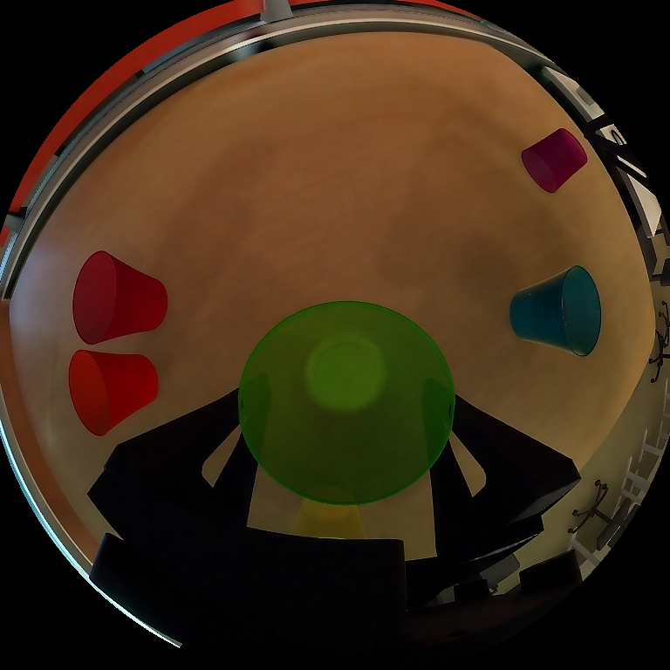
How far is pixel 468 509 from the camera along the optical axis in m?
0.054

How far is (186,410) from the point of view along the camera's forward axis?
20.7cm

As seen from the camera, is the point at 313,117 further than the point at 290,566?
Yes

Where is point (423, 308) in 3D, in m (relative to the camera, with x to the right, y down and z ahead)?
(0.079, -0.024, 0.205)

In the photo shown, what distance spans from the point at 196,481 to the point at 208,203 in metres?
0.252

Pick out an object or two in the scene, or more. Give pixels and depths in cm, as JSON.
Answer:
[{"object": "purple plastic cup", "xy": [542, 167], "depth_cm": 17.6}, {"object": "blue plastic cup", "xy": [534, 311], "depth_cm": 16.0}, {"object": "pink plastic cup", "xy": [133, 302], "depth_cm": 14.4}, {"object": "red plastic cup", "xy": [92, 374], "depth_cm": 15.2}, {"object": "green plastic cup", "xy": [382, 427], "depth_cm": 12.3}]

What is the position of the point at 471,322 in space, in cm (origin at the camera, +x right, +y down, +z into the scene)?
(13.1, -1.2, 20.6)

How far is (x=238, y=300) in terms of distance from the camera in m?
0.205

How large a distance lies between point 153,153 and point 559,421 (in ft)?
2.191

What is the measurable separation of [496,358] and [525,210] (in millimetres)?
190

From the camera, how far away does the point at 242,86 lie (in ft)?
0.647

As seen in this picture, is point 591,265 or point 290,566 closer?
point 290,566

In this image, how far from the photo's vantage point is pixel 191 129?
0.652 feet

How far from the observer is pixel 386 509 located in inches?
8.26

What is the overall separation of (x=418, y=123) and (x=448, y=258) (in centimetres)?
18.4

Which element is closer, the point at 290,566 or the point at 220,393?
the point at 290,566

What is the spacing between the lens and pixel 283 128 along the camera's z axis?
0.200 meters

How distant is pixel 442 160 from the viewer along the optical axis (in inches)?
7.94
